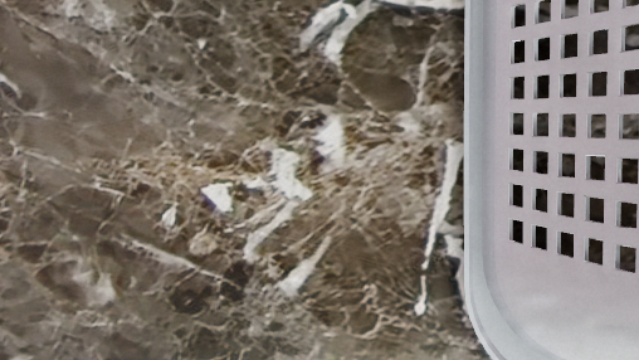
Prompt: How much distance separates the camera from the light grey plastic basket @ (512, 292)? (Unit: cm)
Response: 28.4

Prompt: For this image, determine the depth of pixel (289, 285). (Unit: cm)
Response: 30.0

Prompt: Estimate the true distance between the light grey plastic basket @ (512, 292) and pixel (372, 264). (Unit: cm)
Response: 4.4

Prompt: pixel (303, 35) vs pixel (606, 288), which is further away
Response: pixel (303, 35)

